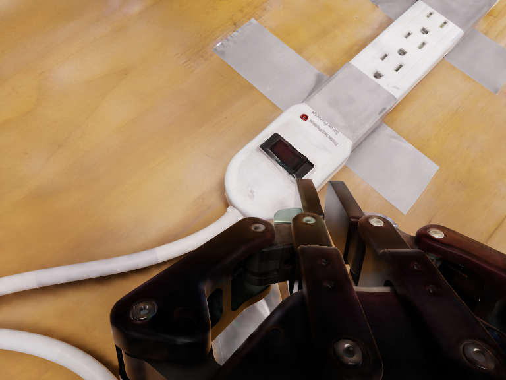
which direction should the robot hand go, and how much, to face the power strip switch at pixel 296,159 straight on

left by 0.6 centimetres, up by 0.5 centimetres

What is the depth value of pixel 171,5?
1) 27.9 centimetres
2) 54.9 centimetres
3) 107.9 centimetres

1)

The duct tape at pixel 375,152, left or right of the fingertips, and how much?
1) left by 5.6 centimetres
2) right by 5.6 centimetres

2)

L/R offset to pixel 489,4 from the tips?
1) left by 14.8 centimetres
2) right by 14.8 centimetres

2)

